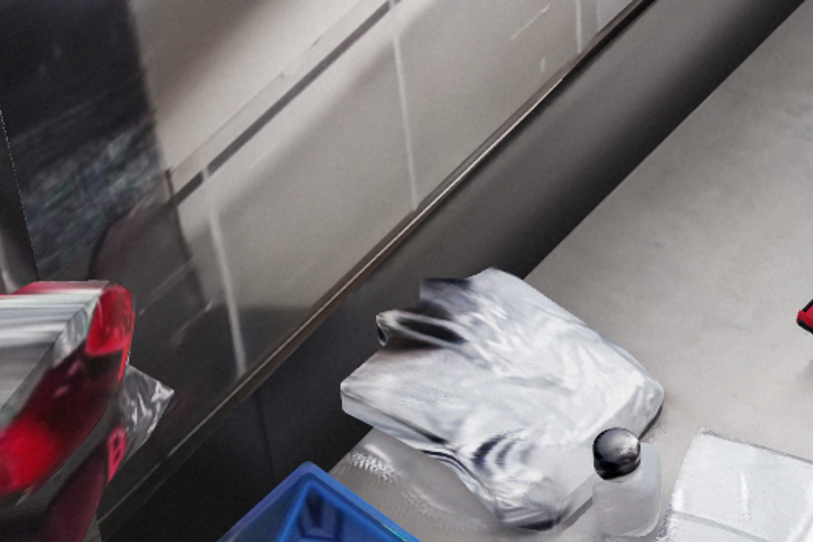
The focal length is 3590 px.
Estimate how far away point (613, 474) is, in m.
2.98
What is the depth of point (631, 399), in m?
3.08
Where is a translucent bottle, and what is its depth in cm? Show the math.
Location: (619, 500)
Edges: (592, 489), (661, 489)
Apparent size = 661 - 592 = 69 px
True size ~ 6.1 cm
Depth = focal length * true size / apparent size = 3590 * 6.1 / 69 = 317.4 cm
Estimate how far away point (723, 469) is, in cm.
303.3
